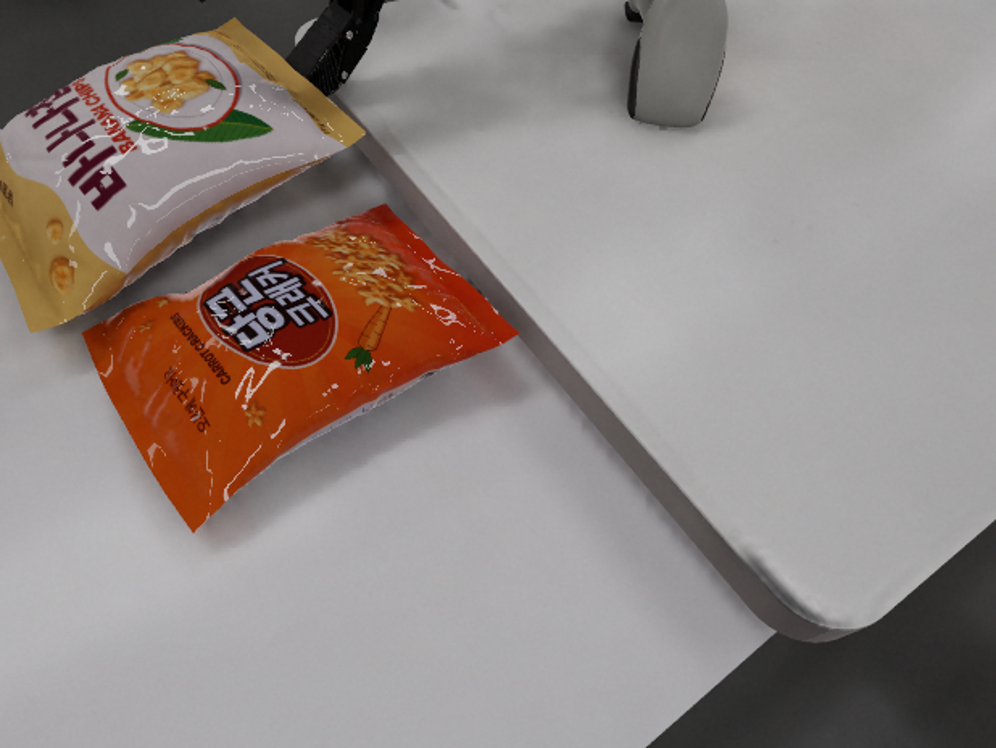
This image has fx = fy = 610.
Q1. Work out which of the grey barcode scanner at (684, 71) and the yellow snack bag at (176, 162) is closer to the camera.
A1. the yellow snack bag

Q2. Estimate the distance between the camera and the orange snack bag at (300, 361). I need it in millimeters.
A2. 334 mm

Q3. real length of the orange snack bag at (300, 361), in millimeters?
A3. 217 mm

